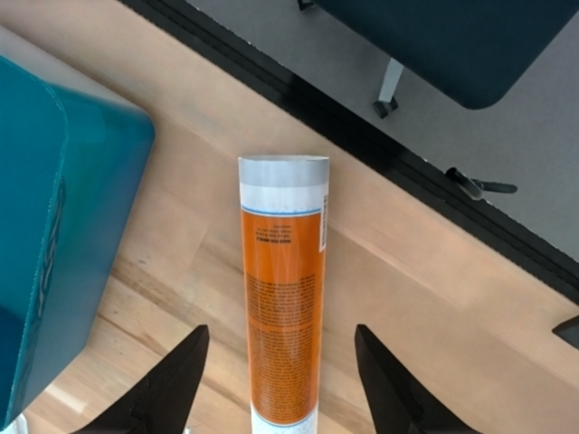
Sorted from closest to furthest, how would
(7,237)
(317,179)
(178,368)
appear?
(178,368) < (317,179) < (7,237)

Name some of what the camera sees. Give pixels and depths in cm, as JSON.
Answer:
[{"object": "orange sealant tube", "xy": [293, 290], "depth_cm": 13.4}]

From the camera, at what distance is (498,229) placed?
15.6 centimetres

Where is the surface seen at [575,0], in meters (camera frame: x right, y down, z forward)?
(0.396, -0.300, 0.357)

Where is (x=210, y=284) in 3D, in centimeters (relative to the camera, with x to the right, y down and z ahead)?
(-6.1, 5.2, 19.9)

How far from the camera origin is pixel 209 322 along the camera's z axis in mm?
210

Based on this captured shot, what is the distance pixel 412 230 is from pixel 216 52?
158 mm

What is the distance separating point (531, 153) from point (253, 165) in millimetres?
1106

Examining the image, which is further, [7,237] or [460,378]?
[7,237]

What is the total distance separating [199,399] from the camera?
23.8cm

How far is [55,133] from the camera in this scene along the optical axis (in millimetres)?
183

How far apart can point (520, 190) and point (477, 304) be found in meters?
0.99

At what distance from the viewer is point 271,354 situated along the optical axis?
0.481 ft

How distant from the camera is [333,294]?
18.3cm

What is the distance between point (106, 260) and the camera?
192 mm

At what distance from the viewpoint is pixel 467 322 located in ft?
0.56

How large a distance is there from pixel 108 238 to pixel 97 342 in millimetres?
132

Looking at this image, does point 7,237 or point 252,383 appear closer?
point 252,383
